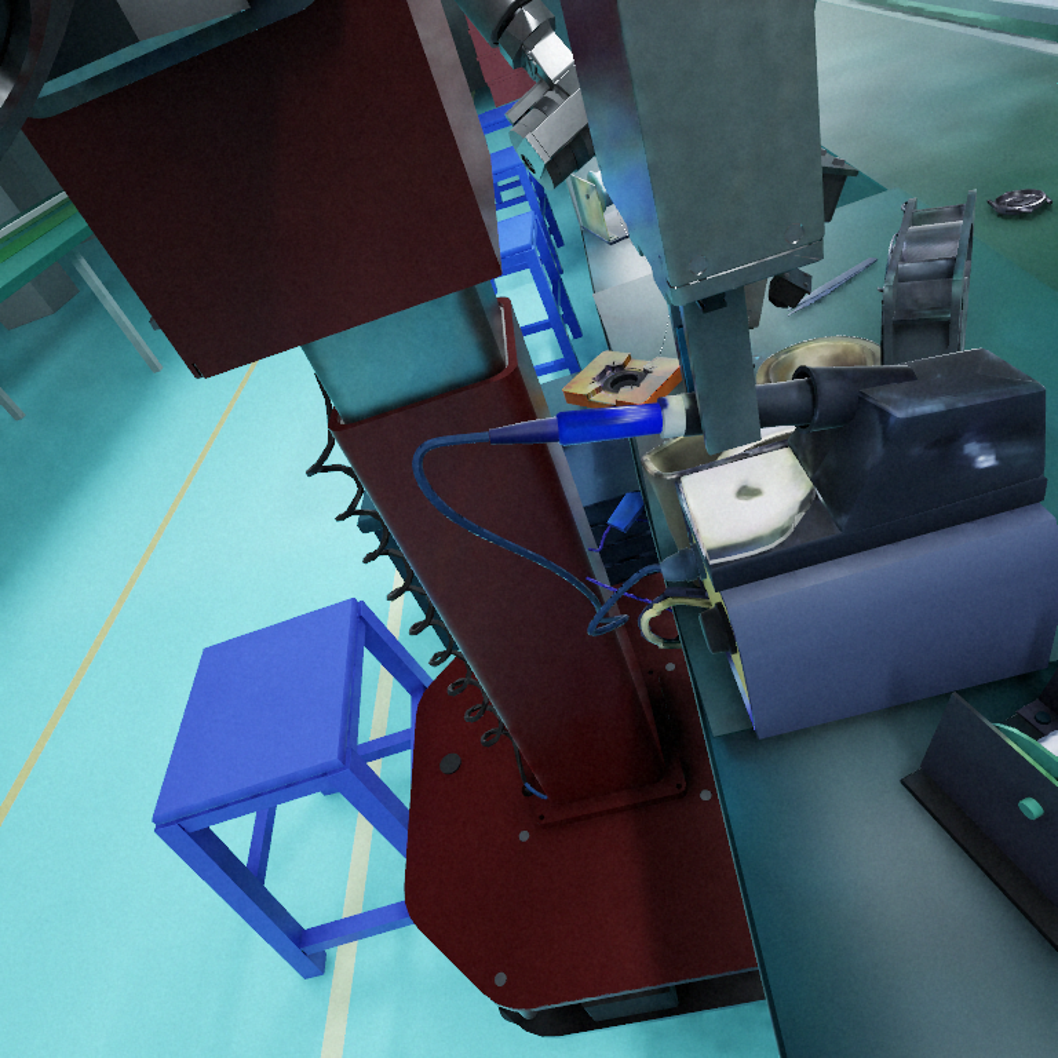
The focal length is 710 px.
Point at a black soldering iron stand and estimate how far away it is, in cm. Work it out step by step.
Pixel: (960, 436)
Edge pixels: (840, 366), (889, 544)
Size in the image = sqrt((889 - 840)**2 + (544 - 366)**2) = 185 px
Actual size ~ 8.3 cm
Distance from the camera = focal length * actual size / size in the image = 710 * 8.3 / 185 = 31.9 cm
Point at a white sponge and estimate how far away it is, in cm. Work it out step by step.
Pixel: (754, 504)
Edge pixels: (694, 522), (813, 488)
Size in the image = sqrt((813 - 694)**2 + (522 - 488)**2) = 124 px
Actual size ~ 5.8 cm
Distance from the camera = focal length * actual size / size in the image = 710 * 5.8 / 124 = 33.2 cm
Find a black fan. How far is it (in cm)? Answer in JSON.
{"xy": [936, 287], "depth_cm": 43.5}
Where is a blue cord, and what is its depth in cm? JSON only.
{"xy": [423, 481], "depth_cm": 31.4}
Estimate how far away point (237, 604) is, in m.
1.890
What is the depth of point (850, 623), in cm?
32.2
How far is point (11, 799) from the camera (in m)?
1.607
